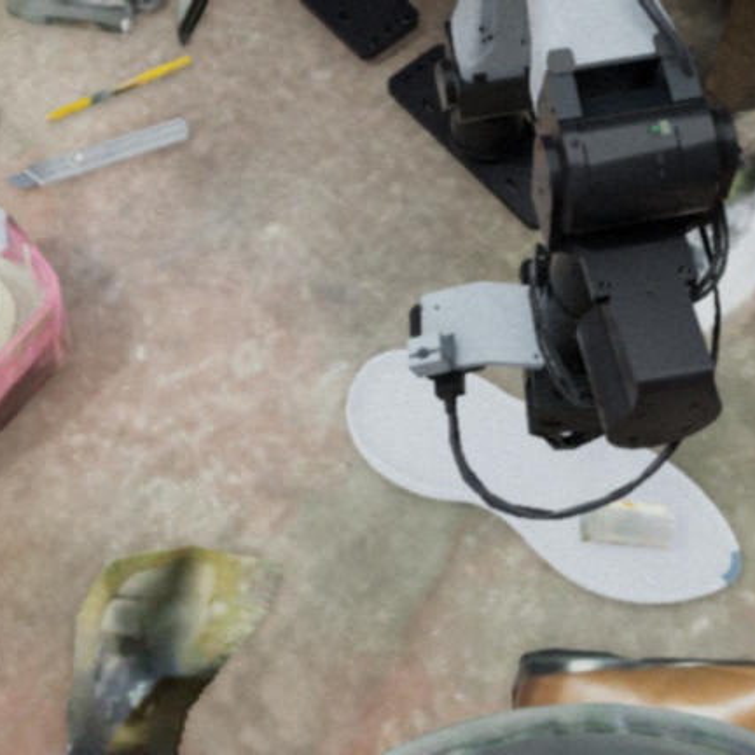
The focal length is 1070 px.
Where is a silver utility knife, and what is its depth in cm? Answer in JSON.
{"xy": [161, 133], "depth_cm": 94.2}
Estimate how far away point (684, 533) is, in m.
0.813
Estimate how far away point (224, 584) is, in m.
0.781
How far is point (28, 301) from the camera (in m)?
0.807
